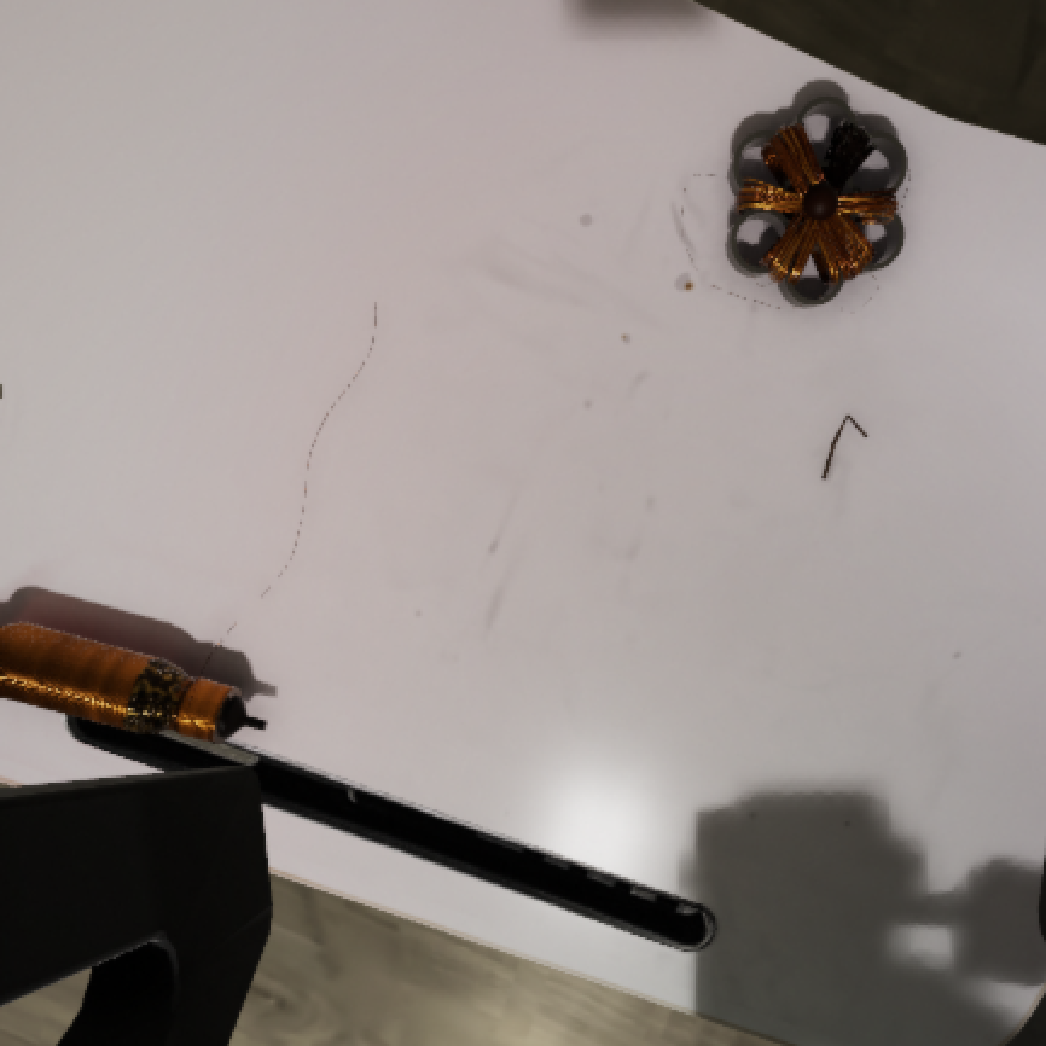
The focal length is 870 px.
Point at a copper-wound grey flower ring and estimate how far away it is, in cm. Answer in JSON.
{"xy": [803, 201], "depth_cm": 29.2}
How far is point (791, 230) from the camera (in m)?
0.293
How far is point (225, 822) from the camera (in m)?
0.063
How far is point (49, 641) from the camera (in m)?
0.322
